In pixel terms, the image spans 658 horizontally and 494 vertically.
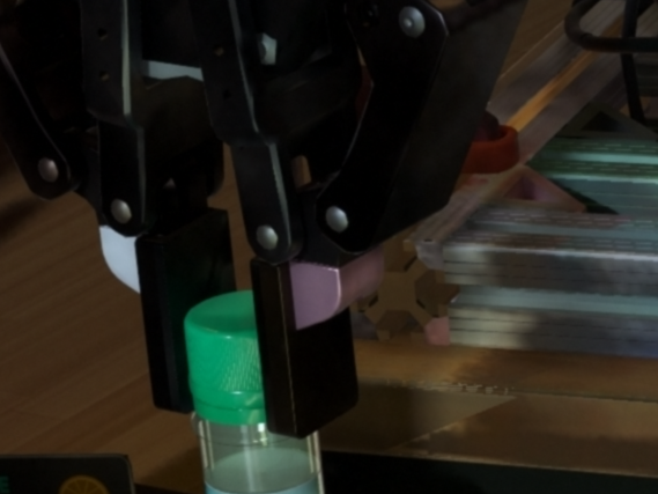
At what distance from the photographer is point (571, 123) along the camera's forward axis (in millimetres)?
1691

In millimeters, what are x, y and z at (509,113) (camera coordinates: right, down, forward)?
(66, -49, 1705)

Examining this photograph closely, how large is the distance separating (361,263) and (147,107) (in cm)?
5.2

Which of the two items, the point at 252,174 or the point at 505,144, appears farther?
the point at 505,144

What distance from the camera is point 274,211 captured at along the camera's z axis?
89.6 centimetres

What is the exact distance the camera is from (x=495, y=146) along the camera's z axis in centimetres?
162.7

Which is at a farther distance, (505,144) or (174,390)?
(505,144)

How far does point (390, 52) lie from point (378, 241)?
4.1 centimetres

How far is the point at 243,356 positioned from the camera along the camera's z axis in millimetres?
917

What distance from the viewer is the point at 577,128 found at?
1.68 metres

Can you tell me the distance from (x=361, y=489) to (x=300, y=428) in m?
0.69

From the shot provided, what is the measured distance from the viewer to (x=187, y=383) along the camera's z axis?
93.4cm

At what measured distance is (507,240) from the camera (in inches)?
62.19

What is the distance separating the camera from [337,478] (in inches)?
63.07

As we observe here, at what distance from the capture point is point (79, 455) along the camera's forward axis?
3.967ft

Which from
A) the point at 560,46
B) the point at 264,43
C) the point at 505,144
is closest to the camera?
the point at 264,43

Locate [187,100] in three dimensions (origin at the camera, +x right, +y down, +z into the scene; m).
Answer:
(-0.028, -0.029, 0.921)

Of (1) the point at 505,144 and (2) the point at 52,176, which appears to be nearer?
(2) the point at 52,176

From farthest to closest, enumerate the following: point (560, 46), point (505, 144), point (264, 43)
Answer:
point (560, 46), point (505, 144), point (264, 43)

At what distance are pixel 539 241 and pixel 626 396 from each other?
68 mm

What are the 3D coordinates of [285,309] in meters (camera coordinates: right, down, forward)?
(-0.009, 0.012, 0.907)

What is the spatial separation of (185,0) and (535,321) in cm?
69.4
